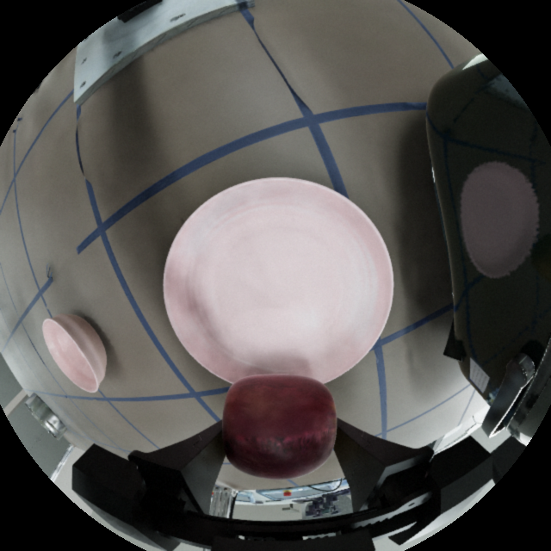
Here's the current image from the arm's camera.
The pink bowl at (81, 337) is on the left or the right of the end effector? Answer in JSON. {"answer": "left"}
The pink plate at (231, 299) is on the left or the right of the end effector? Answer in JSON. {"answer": "left"}
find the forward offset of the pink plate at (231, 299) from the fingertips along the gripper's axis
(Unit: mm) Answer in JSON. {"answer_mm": 70}
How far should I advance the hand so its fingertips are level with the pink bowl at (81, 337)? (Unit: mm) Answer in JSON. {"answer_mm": 46}
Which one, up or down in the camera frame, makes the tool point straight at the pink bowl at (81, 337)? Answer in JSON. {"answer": "up"}
